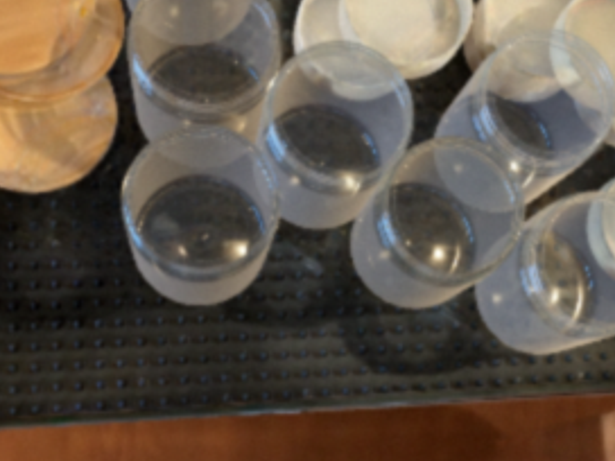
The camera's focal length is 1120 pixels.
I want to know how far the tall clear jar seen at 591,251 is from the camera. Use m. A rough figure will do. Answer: 0.53
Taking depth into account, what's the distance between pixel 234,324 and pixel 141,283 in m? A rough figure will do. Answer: 0.05
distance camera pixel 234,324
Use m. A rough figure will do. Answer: 0.53
